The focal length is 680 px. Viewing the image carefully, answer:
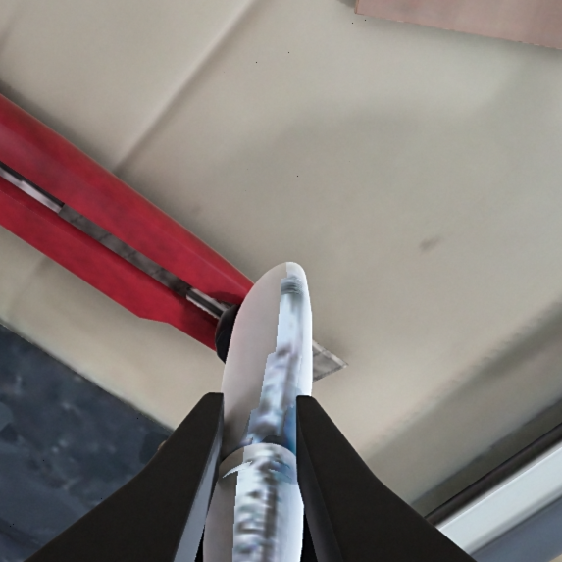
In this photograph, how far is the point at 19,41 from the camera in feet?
0.58

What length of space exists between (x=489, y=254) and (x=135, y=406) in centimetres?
13.0

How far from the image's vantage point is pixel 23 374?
23.3cm

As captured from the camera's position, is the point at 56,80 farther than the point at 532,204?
No

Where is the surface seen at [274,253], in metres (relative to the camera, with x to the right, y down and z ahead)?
(-0.002, -0.008, 0.208)

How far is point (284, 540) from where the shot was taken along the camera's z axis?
0.09 m

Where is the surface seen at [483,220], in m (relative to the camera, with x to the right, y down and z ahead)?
(0.061, -0.018, 0.204)

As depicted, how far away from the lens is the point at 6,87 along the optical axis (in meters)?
0.18

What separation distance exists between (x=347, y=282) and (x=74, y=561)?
16.1 cm

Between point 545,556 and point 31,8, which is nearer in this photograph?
point 31,8

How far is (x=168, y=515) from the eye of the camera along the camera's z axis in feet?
0.23

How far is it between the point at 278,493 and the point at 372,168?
0.12 metres

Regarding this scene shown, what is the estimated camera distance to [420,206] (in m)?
0.20

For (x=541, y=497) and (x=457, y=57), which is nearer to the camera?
(x=457, y=57)

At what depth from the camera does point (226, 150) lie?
192 millimetres

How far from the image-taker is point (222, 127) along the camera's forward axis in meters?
0.19

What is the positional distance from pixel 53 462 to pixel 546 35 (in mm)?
217
